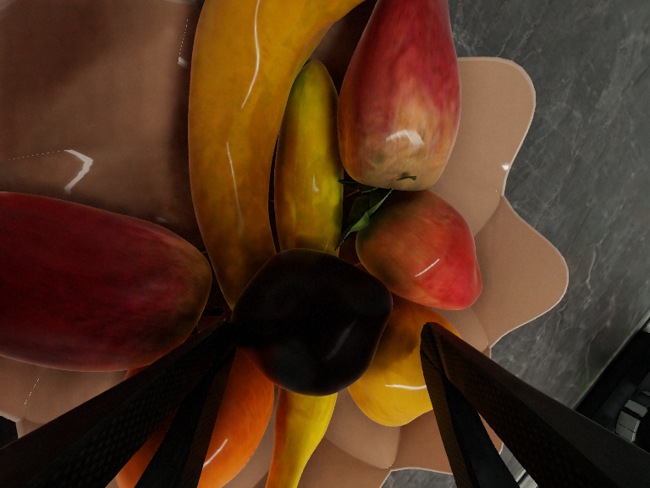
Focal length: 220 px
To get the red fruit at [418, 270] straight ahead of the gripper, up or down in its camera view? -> up
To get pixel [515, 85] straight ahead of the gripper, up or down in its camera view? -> up
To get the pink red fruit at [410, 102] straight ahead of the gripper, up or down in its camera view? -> up
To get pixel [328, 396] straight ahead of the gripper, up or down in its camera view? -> down
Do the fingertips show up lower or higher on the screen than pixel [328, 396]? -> higher
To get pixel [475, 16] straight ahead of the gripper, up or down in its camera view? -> up
